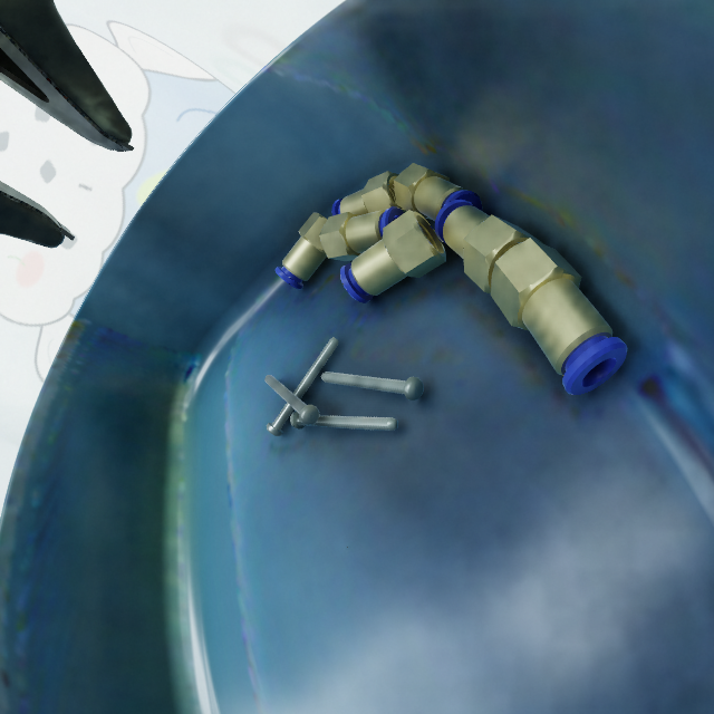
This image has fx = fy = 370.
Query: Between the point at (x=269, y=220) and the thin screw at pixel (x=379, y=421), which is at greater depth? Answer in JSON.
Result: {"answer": "point at (x=269, y=220)"}
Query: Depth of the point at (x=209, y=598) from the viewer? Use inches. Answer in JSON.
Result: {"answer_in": 3.6}
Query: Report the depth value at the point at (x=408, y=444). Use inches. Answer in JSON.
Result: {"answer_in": 3.0}
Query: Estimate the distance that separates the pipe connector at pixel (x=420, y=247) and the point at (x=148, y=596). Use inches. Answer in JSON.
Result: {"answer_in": 5.2}
